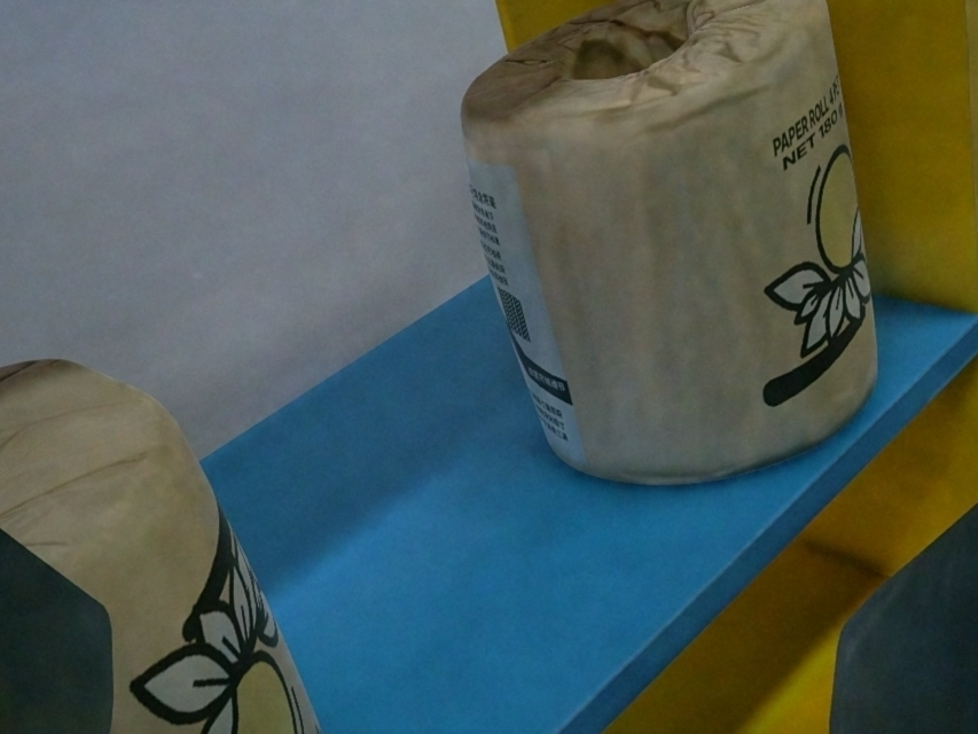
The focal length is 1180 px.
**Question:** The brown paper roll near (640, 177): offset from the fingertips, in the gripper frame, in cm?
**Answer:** 3.2 to the right; 1.2 up; 20.0 forward

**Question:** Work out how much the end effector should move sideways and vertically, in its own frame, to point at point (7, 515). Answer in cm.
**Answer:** 8.3 to the left; 3.1 down

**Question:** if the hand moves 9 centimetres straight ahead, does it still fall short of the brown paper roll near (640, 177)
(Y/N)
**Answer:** Y.

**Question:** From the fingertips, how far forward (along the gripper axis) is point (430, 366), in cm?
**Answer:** 33.5

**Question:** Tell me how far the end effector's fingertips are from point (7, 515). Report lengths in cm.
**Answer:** 12.6

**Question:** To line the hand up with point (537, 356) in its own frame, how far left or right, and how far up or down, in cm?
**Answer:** 0.8 to the right; 4.6 down

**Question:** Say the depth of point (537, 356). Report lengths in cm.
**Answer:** 34.9

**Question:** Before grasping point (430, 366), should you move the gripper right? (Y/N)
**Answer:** N.

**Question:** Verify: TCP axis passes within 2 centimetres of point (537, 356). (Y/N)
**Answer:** N.

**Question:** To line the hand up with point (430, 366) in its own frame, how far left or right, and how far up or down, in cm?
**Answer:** 3.1 to the left; 7.5 down

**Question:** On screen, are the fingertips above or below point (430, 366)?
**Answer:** Below.

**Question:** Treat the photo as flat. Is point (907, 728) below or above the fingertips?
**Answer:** Below.

